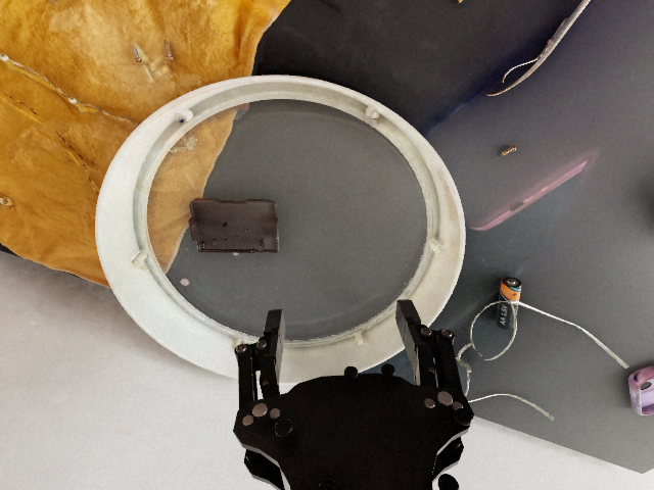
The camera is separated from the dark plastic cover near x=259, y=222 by 202 mm.
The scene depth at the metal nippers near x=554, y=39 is 166 mm.
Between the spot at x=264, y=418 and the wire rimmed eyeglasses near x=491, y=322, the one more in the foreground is the spot at x=264, y=418.
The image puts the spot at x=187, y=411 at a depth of 218 mm.
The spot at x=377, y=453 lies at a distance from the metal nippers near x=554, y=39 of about 223 mm.
